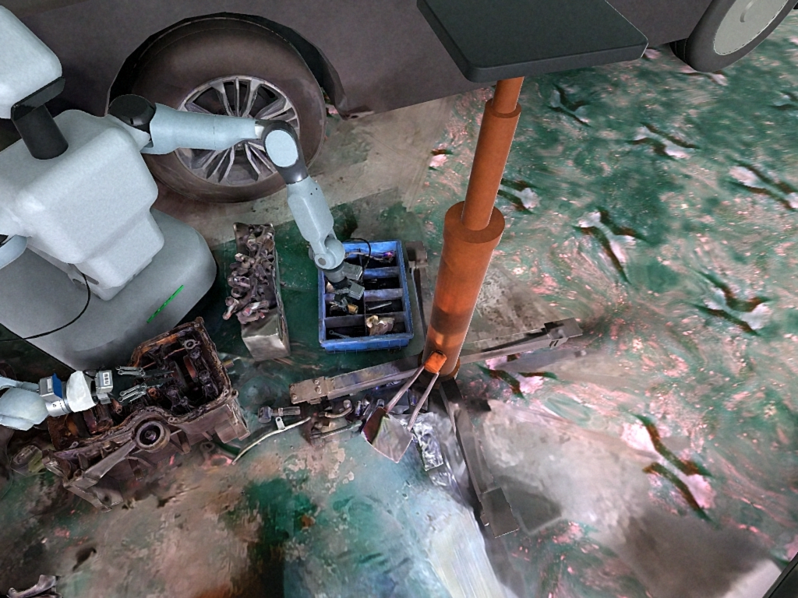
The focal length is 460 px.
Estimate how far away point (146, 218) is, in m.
1.225
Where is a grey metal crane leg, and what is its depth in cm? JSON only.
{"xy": [298, 393], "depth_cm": 143.9}
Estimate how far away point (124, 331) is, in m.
1.387
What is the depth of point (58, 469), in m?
1.080
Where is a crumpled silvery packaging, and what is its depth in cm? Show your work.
Position in the image: (429, 433)
Opposite edges: (420, 413), (430, 468)
Span in pixels = √((430 - 420)² + (468 - 413)²) = 56 px
Real span ≈ 17.6 cm
Depth = focal length × real span / span in pixels = 460 × 17.6 / 56 = 144.6 cm
